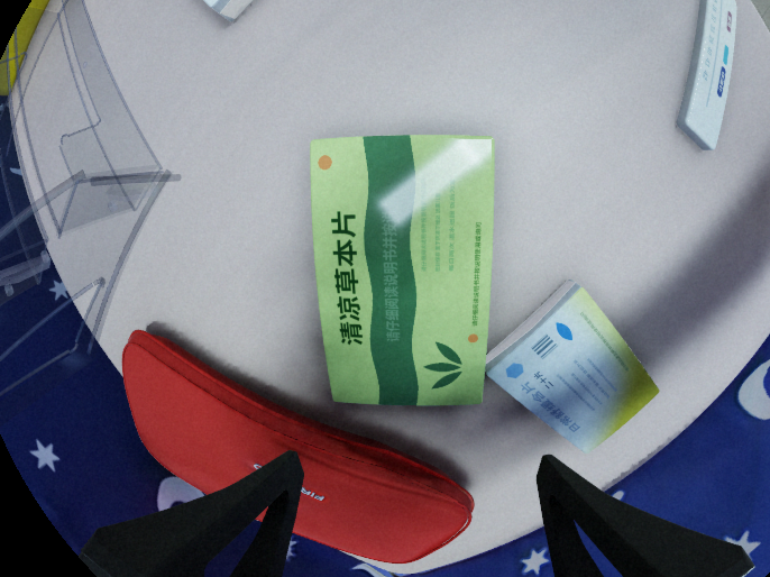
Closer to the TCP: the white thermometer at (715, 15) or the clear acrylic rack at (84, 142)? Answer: The clear acrylic rack.
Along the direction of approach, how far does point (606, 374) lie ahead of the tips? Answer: ~5.8 cm.
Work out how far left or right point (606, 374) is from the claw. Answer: 10.0 cm right.
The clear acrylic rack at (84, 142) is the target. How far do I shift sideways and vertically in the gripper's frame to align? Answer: 16.3 cm left, 12.7 cm up.
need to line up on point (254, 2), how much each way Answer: 9.2 cm left, 20.1 cm up.
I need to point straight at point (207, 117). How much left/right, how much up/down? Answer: 11.6 cm left, 13.6 cm up.
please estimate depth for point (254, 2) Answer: ~12.3 cm.
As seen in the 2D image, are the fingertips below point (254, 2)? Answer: Yes.
